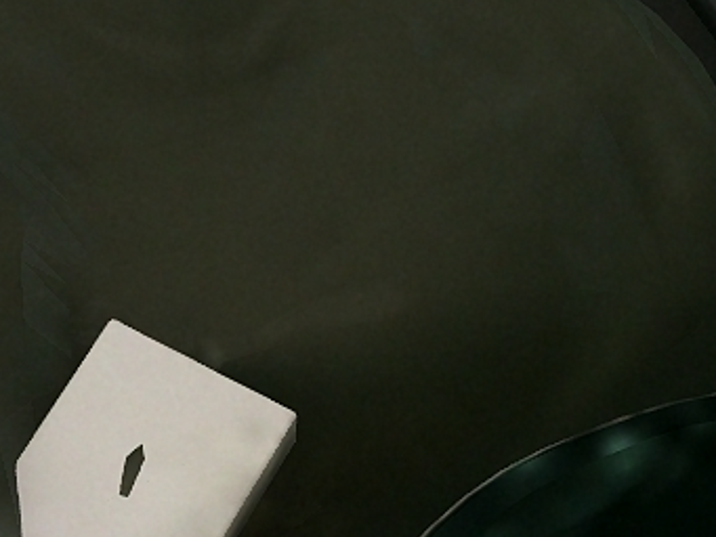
Q: Estimate how far from the lens the white rectangular block at [171, 506] is. Use millimeters.
A: 810 millimetres.
Q: Tell me the distance from the viewpoint to point [467, 38]. Use millimeters.
A: 908 millimetres.
Q: camera to point [441, 485] distance pls
Use millimeters.
A: 860 millimetres.
Q: In this picture, how far from the camera is point [660, 393] (millimeters)?
A: 884 millimetres.
Q: What distance separates point [34, 437] from the camera (millimeters)?
A: 816 millimetres.
Q: Point [122, 498] closer than 1200 millimetres to the lens? (Y/N)
A: Y.
